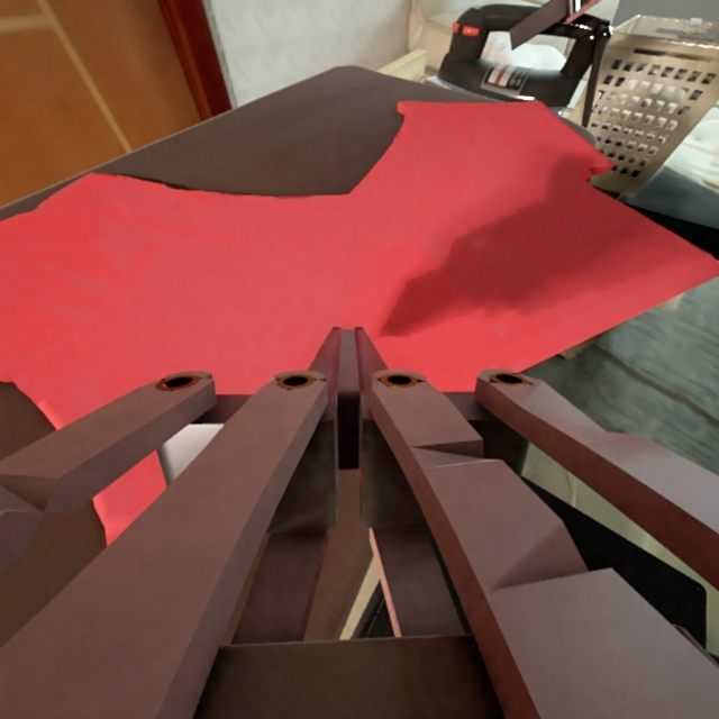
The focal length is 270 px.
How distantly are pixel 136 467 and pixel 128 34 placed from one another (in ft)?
3.277

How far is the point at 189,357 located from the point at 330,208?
5.70 inches

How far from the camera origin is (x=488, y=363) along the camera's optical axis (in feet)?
0.454

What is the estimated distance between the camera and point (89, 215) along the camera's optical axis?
193 millimetres

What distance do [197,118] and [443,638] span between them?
113.3cm

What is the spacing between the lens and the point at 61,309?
150mm

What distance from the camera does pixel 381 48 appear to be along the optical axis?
1.029 m

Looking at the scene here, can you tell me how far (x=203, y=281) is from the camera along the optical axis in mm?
163

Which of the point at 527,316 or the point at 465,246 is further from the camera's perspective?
the point at 465,246

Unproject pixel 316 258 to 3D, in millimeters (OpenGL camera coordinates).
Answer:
(-28, 64, -175)

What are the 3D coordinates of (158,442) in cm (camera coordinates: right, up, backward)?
(-2.5, -1.0, -3.4)

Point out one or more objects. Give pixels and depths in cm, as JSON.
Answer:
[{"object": "black iron cord", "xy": [590, 91], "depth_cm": 33.2}, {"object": "white laundry basket", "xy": [627, 34], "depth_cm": 61.0}]

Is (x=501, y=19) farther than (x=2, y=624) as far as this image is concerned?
Yes

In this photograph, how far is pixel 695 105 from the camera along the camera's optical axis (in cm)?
61.8

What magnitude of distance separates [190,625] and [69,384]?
17.0 cm

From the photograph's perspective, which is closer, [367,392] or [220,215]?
[367,392]

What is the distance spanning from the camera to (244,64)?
74.6 cm

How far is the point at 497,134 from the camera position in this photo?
0.272 metres
